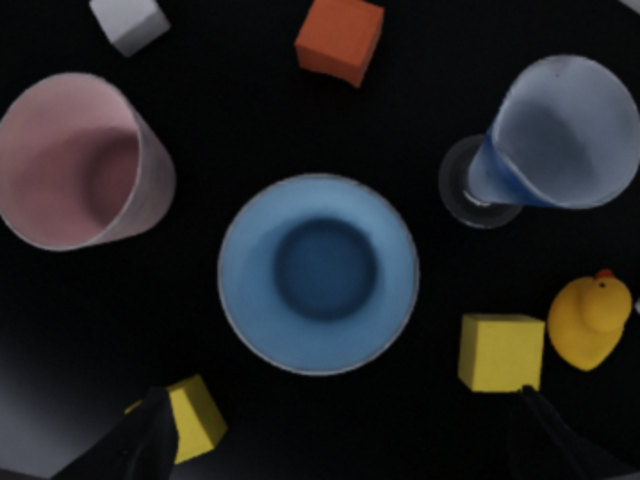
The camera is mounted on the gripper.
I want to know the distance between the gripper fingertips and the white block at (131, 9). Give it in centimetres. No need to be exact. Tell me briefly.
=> Something like 24 cm.
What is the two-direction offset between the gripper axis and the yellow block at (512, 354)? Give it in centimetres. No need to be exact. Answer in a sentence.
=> The gripper should go 8 cm to the right and 4 cm down.
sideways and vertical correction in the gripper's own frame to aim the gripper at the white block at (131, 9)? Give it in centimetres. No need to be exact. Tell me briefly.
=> It's 11 cm to the left and 11 cm up.
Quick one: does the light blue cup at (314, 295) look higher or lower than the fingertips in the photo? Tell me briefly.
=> The light blue cup at (314, 295) is higher in the photo.
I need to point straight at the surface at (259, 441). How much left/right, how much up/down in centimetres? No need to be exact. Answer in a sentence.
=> The move is 4 cm to the left and 11 cm down.
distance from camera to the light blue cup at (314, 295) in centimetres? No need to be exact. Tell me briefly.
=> 28 cm or so.
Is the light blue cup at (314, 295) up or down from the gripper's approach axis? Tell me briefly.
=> It's down in the gripper's frame.
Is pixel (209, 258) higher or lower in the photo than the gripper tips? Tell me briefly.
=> In the photo, pixel (209, 258) appears higher than the gripper tips.
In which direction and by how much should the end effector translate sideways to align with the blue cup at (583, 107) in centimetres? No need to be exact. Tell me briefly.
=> Around 9 cm to the right.
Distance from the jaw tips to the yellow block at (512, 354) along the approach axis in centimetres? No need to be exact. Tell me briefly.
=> It's 9 cm.
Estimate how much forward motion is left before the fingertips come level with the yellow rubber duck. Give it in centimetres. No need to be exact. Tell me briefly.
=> About 10 cm, forward only.
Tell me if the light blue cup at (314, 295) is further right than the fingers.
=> No
